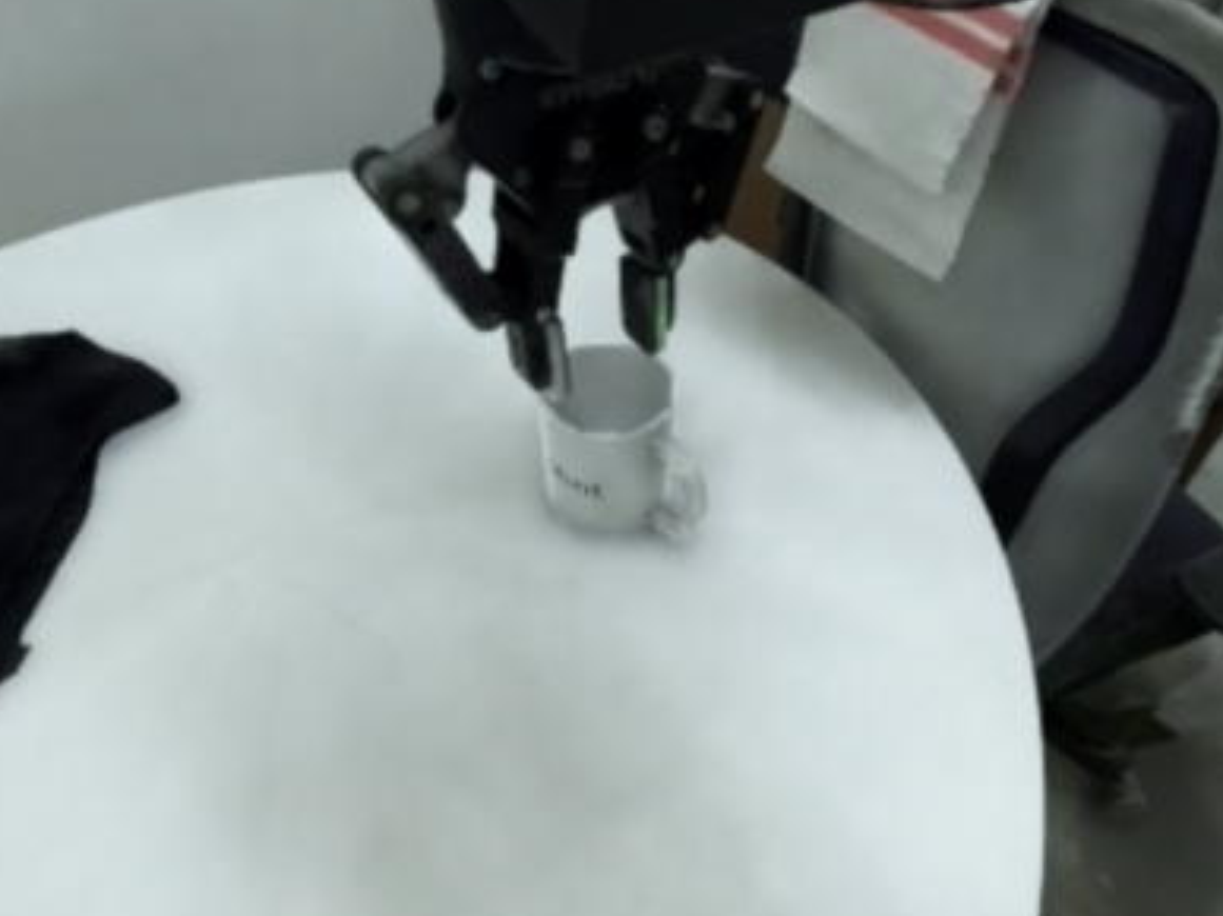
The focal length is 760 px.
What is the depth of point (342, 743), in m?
0.392
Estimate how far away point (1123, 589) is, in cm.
77.9
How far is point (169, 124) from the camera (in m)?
0.965
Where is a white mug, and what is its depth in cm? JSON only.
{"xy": [627, 456], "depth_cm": 44.3}
